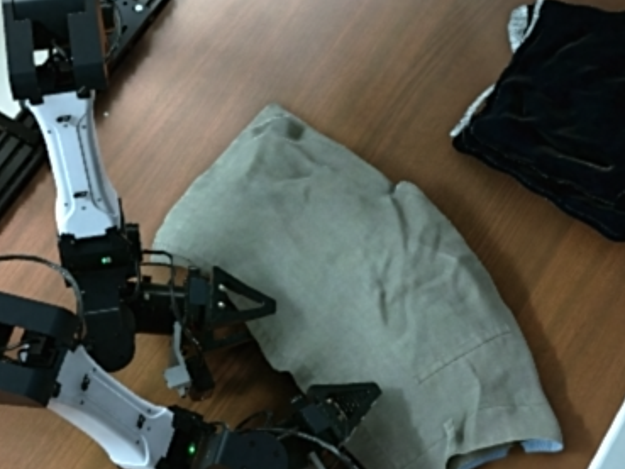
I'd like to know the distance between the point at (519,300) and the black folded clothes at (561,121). about 0.7ft
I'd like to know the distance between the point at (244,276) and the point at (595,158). about 1.4ft
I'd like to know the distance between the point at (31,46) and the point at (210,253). about 1.2ft
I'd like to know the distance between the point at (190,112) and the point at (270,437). about 1.7ft
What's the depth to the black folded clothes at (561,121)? about 5.4ft
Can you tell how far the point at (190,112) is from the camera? about 5.7ft
